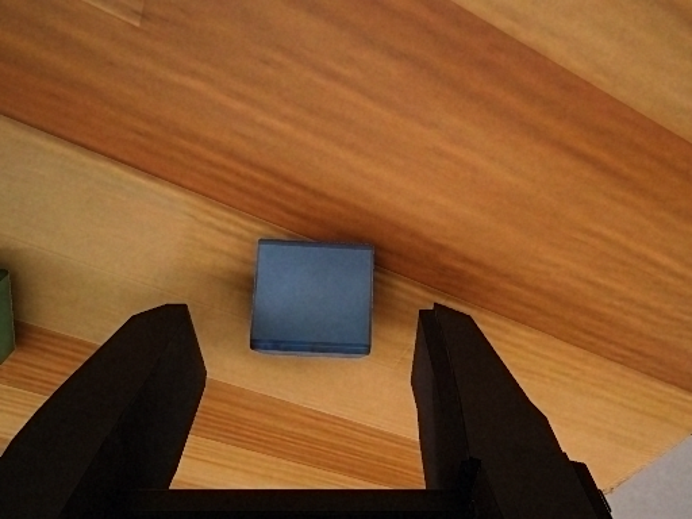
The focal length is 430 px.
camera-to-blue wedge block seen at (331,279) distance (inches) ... 4
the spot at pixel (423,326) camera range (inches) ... 4
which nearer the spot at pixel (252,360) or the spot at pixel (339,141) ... spot at pixel (339,141)
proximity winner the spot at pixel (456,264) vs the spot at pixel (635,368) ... spot at pixel (456,264)
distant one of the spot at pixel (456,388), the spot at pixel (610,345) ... spot at pixel (610,345)
